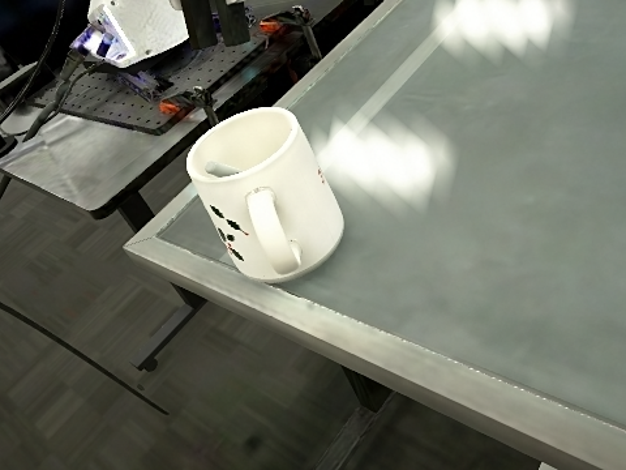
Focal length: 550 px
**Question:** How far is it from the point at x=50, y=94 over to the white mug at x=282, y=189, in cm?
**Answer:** 77.5

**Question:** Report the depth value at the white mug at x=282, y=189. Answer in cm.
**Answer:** 38.5

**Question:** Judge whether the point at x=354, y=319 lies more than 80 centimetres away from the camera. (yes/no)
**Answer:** No.

